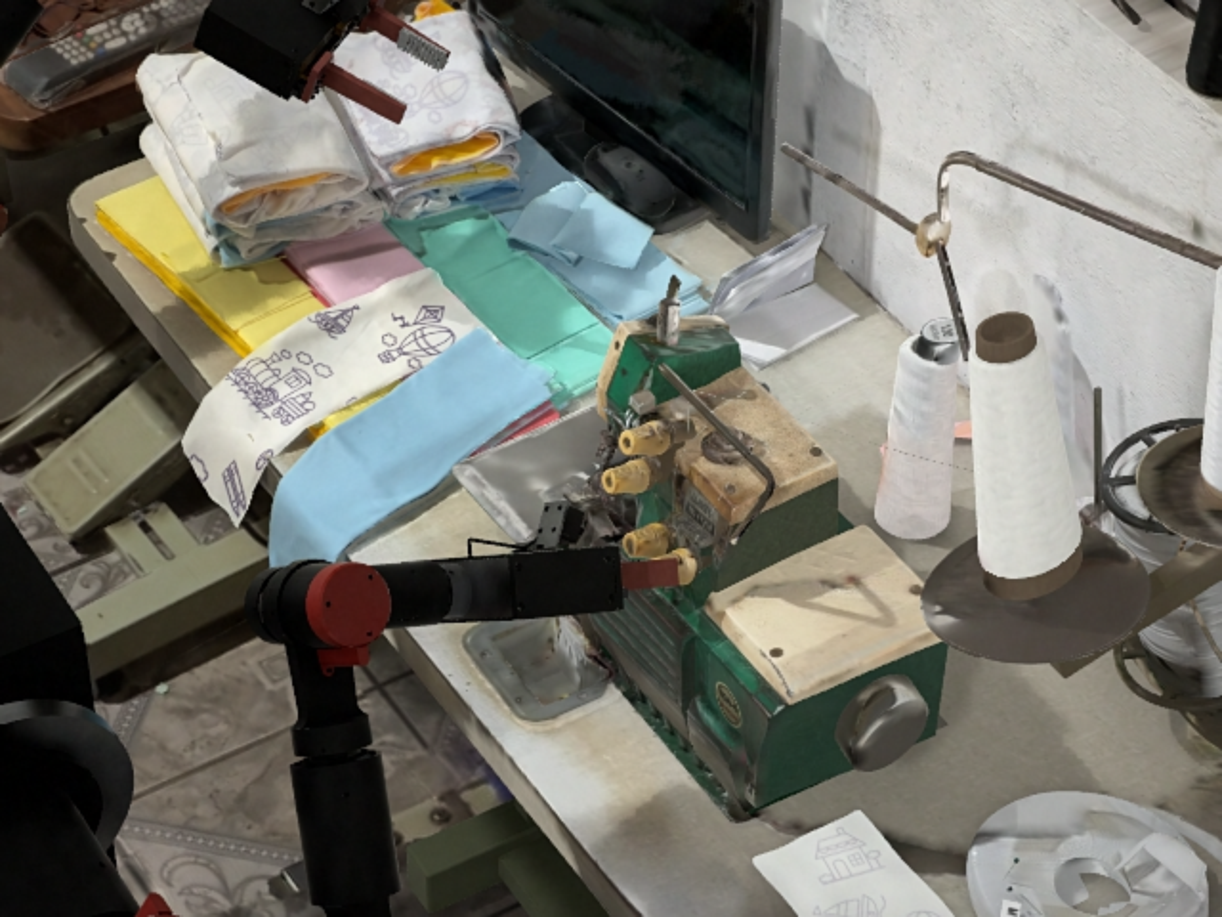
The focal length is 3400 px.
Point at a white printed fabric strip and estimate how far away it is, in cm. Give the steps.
Pixel: (310, 362)
Opposite edges: (196, 472), (451, 292)
Size in the image = sqrt((451 - 196)^2 + (472 - 292)^2) = 312 px
Physical size: about 25.8 cm
Distance from the camera = focal length * physical size / size in the image = 3400 * 25.8 / 312 = 281.2 cm
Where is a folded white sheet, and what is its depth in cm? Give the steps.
Pixel: (755, 323)
Opposite edges: (759, 256), (807, 345)
Size in the image = sqrt((807 - 759)^2 + (345 - 256)^2) = 101 px
Physical size: about 8.5 cm
Distance from the camera = focal length * physical size / size in the image = 3400 * 8.5 / 101 = 286.1 cm
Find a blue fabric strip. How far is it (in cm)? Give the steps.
Pixel: (457, 423)
Opposite edges: (269, 540), (521, 359)
Size in the image = sqrt((521 - 269)^2 + (540 - 359)^2) = 310 px
Physical size: about 25.5 cm
Distance from the camera = focal length * physical size / size in the image = 3400 * 25.5 / 310 = 279.7 cm
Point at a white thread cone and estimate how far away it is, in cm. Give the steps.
Pixel: (1022, 549)
Opposite edges: (1017, 311), (1033, 597)
Size in the image = sqrt((1033 - 1017)^2 + (597 - 311)^2) = 286 px
Physical size: about 18.4 cm
Distance from the camera = focal length * physical size / size in the image = 3400 * 18.4 / 286 = 218.7 cm
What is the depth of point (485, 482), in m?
2.526
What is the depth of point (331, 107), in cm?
287.1
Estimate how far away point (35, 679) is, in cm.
199.9
